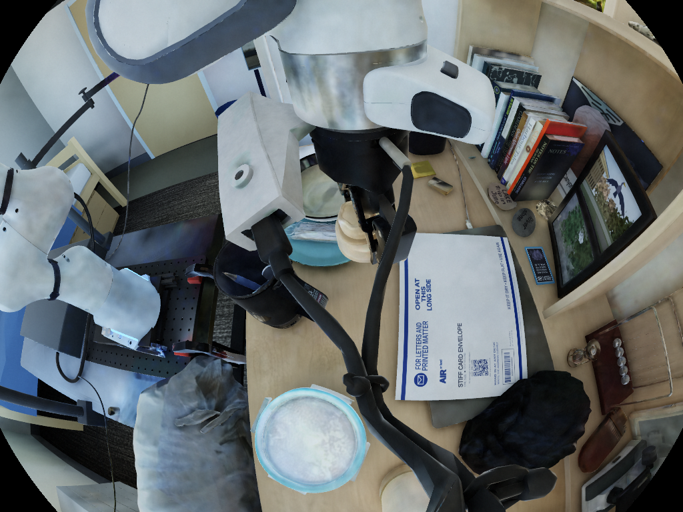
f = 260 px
Answer this for the image: point (433, 116) closer to the camera than the white rectangular mailer at (470, 359)? Answer yes or no.

Yes

depth from camera for the grey laptop at (538, 343)
(in m) Leave out the unit.

0.373

Say how far the grey laptop at (538, 343) is from the swinging ball desk toy at (615, 357). (in m) Leave out the unit.

0.222

Which is at a greater distance from the camera, point (81, 315) or the black book at (545, 159)?

point (81, 315)

